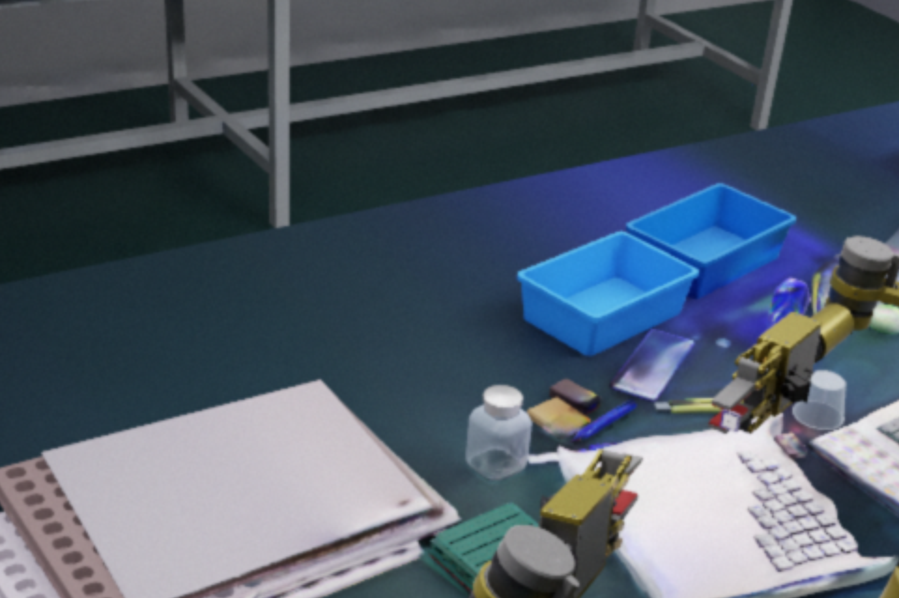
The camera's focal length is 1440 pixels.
Check the length of the blue bin @ (x=606, y=292). Round it.
About 26 cm.
